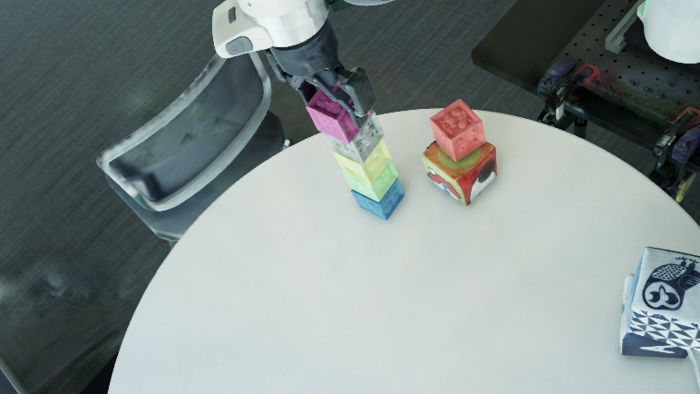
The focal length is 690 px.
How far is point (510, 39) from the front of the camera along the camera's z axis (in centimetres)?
127.3

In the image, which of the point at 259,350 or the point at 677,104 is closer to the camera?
the point at 259,350

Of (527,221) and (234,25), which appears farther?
(527,221)

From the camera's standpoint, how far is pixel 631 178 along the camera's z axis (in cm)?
100.1

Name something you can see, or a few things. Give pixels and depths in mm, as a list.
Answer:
- patterned plush cube (656, 302): 748 mm
- green block (382, 189): 1034 mm
- red block (461, 141): 970 mm
- yellow-green block (380, 154): 980 mm

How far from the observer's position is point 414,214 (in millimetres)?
1070

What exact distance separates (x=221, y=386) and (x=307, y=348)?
14.0 cm

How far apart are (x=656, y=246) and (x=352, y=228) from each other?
43.8 cm

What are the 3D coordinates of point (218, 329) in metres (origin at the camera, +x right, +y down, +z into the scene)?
(-0.204, 0.205, 1.068)

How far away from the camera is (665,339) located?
789 mm

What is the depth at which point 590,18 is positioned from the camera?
1230 millimetres

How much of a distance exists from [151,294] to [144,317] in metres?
0.039

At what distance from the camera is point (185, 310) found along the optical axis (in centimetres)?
110.2

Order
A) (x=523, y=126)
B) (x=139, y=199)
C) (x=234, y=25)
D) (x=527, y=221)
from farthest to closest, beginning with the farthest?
(x=139, y=199)
(x=523, y=126)
(x=527, y=221)
(x=234, y=25)

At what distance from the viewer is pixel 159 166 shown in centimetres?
151.3

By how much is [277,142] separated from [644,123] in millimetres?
989

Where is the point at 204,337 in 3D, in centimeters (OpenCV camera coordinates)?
(-22.5, 21.6, 106.8)

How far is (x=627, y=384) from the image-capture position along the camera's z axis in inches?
34.24
